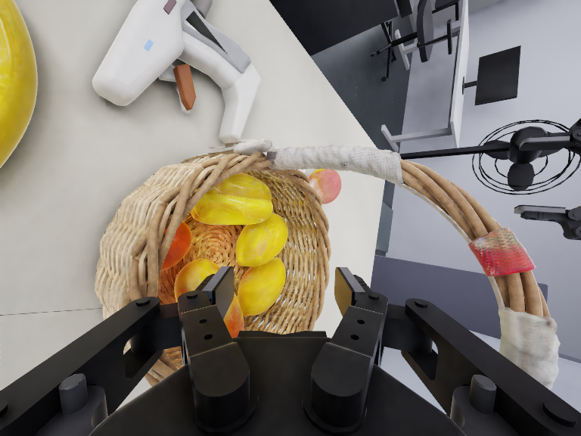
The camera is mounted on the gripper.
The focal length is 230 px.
(1) How much more forward travel do the fingers need to be level with point (201, 110)?
[A] 2.9 cm
[B] 12.3 cm
[C] 6.0 cm
Solution: B
(2) Need the left-right offset of point (72, 217) wrt the fingertips.
[A] right: 16.2 cm
[B] left: 16.2 cm
Solution: B
(3) What's the depth to point (110, 150)?
[A] 4.6 cm
[B] 19.1 cm
[C] 2.2 cm
[D] 9.3 cm
Solution: B
(4) How far does the TCP still need to travel forward to reach the level of point (72, 217)?
[A] 6.4 cm
[B] 3.5 cm
Solution: B
(5) If I wanted my jaws lined up with point (201, 110), how far would I slide sideways?
[A] left: 9.0 cm
[B] right: 9.0 cm
Solution: A
(6) How much should the hand move in the plane perpendicular to the gripper's axis to point right at point (110, 150)?
[A] right: 14.4 cm, down: 8.9 cm
[B] right: 14.4 cm, up: 8.9 cm
[C] left: 14.4 cm, down: 8.9 cm
[D] left: 14.4 cm, up: 8.9 cm
Solution: D
